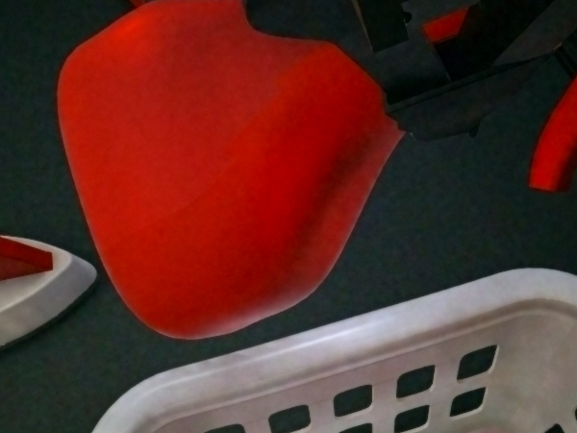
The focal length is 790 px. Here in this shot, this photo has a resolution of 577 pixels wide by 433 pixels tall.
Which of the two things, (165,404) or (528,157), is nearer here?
(165,404)

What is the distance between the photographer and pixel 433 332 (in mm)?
274

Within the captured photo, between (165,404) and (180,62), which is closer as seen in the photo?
(180,62)

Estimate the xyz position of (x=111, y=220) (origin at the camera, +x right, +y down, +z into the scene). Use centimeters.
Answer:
(-3.9, 0.1, 17.3)

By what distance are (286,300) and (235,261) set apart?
0.019 meters

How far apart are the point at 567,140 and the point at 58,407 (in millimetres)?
309

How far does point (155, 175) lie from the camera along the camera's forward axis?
16.7cm

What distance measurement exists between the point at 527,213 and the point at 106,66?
0.298 meters

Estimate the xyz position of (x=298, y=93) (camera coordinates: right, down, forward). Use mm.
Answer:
(2, -24, 152)

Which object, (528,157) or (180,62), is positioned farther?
(528,157)

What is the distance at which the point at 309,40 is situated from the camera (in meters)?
0.152

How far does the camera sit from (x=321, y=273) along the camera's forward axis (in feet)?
0.582

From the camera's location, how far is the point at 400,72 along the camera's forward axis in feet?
0.382

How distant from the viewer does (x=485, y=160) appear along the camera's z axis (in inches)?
17.29

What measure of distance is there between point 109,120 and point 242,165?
0.036 m

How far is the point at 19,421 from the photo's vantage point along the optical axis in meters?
0.379

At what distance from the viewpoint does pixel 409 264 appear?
410 mm
